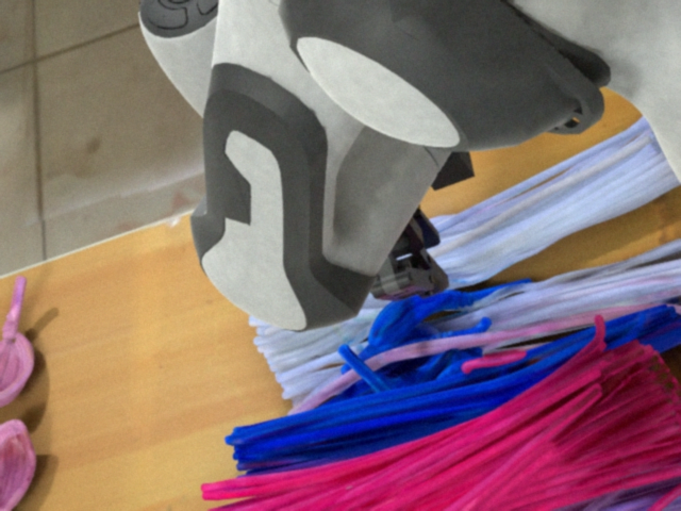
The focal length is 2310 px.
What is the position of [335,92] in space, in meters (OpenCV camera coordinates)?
(-0.002, -0.057, 0.807)

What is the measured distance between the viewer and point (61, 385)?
1658 mm

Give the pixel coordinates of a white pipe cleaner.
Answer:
(634,146)

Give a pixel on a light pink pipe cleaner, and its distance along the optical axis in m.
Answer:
(571, 322), 1.490 m

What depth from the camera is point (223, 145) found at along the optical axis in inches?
41.40

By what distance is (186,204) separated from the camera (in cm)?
229.1

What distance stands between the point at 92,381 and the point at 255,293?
19.83 inches

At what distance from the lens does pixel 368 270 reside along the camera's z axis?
1.181 meters

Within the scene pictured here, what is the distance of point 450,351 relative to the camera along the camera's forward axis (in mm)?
1500

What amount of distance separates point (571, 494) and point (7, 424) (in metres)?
0.436

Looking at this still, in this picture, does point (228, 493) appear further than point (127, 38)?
No

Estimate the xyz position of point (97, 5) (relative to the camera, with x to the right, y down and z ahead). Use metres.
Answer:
(-0.259, -0.266, 2.460)

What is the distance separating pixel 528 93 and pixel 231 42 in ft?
0.812

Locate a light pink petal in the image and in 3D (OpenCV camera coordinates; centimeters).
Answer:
[16,371], at (-23.4, 8.4, 167.2)

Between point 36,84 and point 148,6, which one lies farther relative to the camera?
point 36,84

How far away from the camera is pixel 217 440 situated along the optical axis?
5.194 ft

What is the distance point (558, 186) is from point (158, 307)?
315 mm

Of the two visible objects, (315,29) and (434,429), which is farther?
(434,429)

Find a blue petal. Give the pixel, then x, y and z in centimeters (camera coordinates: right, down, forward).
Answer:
(400, 319), at (3.9, 4.2, 151.7)

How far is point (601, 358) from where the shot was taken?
1.406 meters

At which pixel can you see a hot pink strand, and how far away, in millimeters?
(512, 443), 1393 millimeters

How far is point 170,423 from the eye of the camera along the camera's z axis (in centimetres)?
160.5

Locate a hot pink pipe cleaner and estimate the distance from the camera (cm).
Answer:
(469, 497), 138.9 cm
